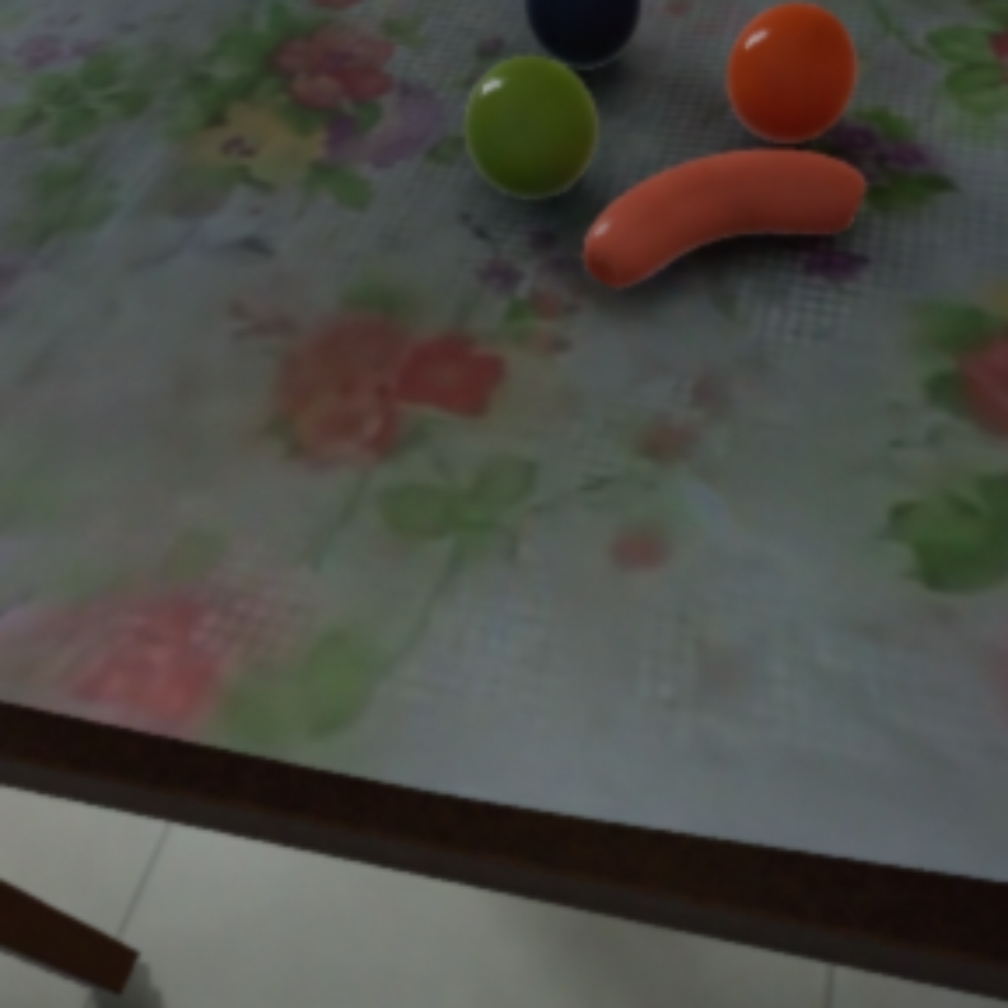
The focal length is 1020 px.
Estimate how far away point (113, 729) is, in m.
0.20
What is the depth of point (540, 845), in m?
0.19
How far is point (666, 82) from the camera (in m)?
0.29
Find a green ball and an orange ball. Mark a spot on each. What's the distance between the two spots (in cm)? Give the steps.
Green ball: at (512, 117), depth ≈ 23.6 cm
Orange ball: at (799, 78), depth ≈ 24.7 cm
Offset in the image plane ≈ 7.0 cm
Depth offset = 24.7 - 23.6 = 1.1 cm
Total distance = √(offset in the image plane² + depth offset²) = √(7.0² + 1.1²) = 7.1 cm
